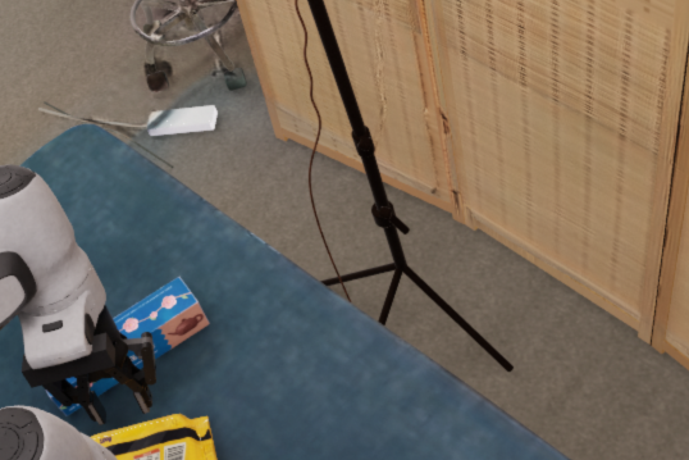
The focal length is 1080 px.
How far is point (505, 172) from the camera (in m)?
2.025
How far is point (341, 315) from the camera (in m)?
1.313
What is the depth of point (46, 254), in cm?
103.8
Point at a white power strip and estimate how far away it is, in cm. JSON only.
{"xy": [170, 118], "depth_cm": 266.2}
